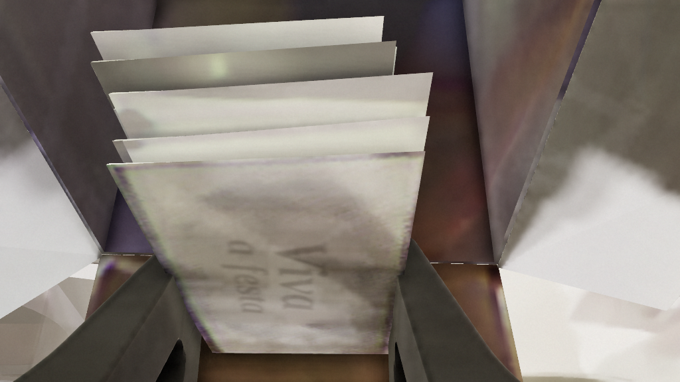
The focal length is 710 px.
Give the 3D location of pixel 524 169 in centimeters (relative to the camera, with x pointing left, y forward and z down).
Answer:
(-2.8, 11.0, -0.3)

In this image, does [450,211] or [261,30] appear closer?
[261,30]

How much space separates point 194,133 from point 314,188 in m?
0.013

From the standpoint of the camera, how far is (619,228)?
4.21 inches

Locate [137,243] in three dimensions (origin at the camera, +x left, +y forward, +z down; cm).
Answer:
(3.7, 13.1, 1.0)

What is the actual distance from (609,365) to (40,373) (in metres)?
0.346

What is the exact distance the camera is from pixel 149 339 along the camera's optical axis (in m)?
0.080

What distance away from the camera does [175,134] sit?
2.84 inches

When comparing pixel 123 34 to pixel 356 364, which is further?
pixel 356 364

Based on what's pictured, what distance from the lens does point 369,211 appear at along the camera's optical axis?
78 mm

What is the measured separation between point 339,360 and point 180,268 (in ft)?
0.131

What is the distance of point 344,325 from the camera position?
0.101 meters

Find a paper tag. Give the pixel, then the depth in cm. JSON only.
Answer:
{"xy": [296, 281], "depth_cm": 9.0}

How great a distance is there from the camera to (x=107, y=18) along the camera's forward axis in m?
0.132

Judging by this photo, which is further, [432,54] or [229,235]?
[432,54]

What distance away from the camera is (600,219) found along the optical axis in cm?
10.8

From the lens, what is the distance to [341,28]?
0.075 meters
